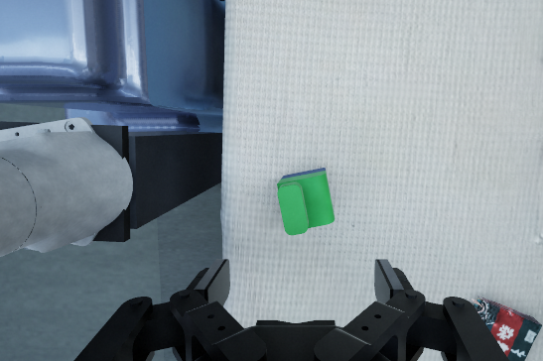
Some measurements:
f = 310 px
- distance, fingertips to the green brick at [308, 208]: 20 cm
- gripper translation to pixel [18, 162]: 30 cm left / 5 cm up / 14 cm forward
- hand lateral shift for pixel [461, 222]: 23 cm right
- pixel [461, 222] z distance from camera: 47 cm
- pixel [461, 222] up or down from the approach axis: down
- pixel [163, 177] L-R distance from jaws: 26 cm left
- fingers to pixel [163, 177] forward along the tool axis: 36 cm
